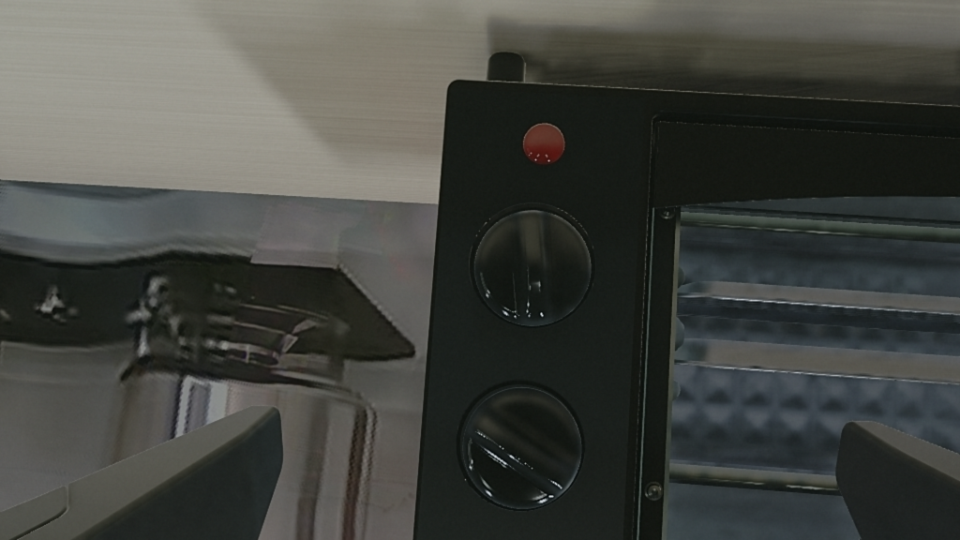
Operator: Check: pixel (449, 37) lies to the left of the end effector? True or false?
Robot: True.
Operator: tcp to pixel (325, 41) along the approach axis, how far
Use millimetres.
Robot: 170 millimetres.
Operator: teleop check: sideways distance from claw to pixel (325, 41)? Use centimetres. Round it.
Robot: Left: 8 centimetres.
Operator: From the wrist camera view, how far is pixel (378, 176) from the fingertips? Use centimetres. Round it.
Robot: 38 centimetres.
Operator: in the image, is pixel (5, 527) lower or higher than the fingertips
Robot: Lower.
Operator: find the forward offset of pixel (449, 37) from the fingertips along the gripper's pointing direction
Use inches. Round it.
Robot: 6 inches.
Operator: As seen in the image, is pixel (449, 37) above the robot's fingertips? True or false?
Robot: True.
